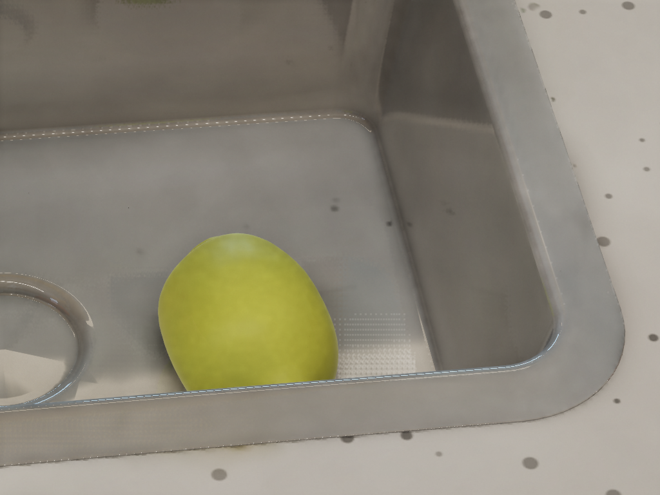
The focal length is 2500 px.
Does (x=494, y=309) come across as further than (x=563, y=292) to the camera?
Yes

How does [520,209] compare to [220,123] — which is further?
[220,123]

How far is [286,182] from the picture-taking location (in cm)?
64.0

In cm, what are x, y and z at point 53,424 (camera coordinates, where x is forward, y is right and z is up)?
(49.2, -5.4, -3.5)

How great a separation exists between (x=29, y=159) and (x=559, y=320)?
175 millimetres

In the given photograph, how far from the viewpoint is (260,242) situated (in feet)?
1.887

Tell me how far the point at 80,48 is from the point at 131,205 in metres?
0.042

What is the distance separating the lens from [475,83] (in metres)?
0.577

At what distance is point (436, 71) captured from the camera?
1.987 ft

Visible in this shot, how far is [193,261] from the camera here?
573 millimetres

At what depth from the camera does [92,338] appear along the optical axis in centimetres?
59.8

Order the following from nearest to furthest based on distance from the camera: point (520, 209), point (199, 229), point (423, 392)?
1. point (423, 392)
2. point (520, 209)
3. point (199, 229)

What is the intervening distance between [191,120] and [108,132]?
0.022 metres

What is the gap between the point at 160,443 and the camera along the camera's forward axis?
492 millimetres

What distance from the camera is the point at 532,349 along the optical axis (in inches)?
21.09

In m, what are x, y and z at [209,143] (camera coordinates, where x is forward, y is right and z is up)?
(0.648, -0.031, 0.027)

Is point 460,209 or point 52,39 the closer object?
point 460,209

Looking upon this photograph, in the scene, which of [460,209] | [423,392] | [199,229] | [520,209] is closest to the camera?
[423,392]

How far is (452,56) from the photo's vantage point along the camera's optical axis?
0.594m

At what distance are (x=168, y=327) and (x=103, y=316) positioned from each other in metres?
0.037

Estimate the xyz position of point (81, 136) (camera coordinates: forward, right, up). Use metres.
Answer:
(0.646, -0.064, 0.029)

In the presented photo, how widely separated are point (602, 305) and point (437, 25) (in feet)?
0.356
